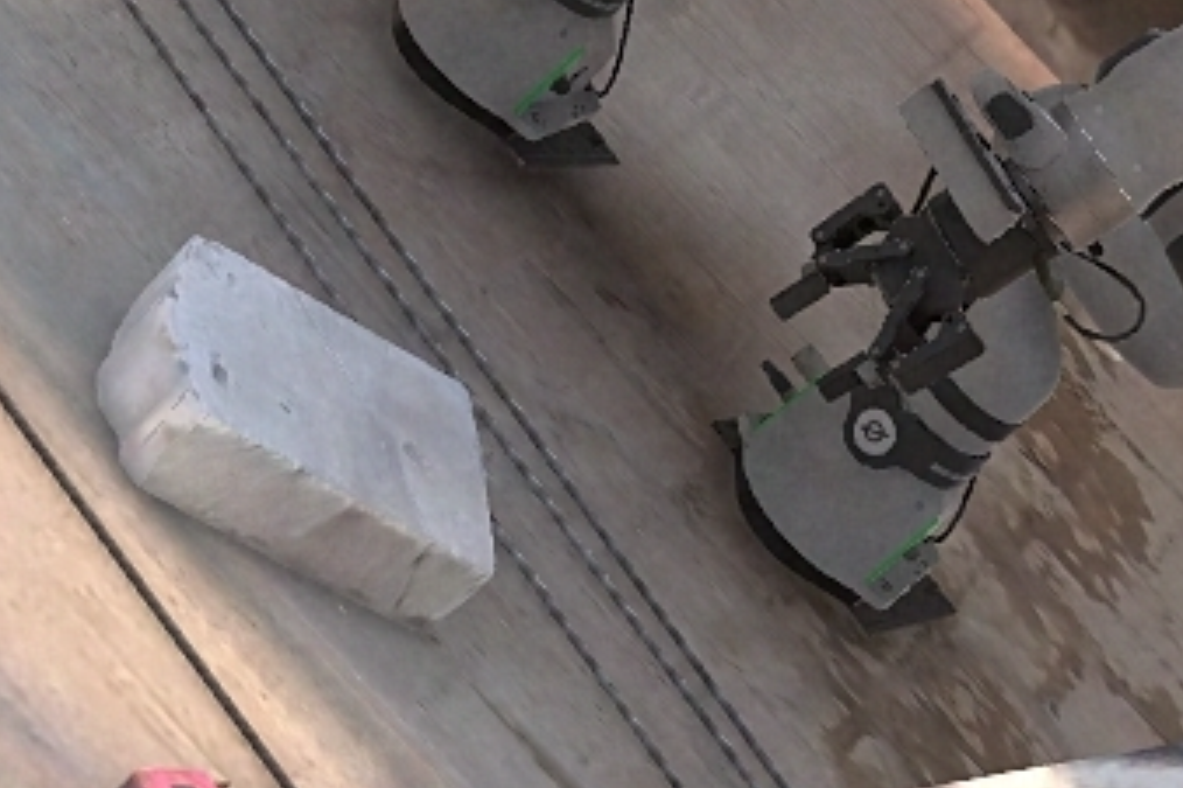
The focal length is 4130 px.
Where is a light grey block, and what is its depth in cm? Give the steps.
Pixel: (330, 499)
Edge pixels: (117, 329), (493, 546)
Apparent span = √((493 - 117)² + (546 - 329)²) = 434 px
Actual span ≈ 28.4 cm
Distance from the camera = focal length × actual span / apparent span = 4130 × 28.4 / 434 = 270.3 cm
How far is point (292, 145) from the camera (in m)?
3.030
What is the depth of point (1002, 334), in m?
3.038
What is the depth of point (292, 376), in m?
2.649
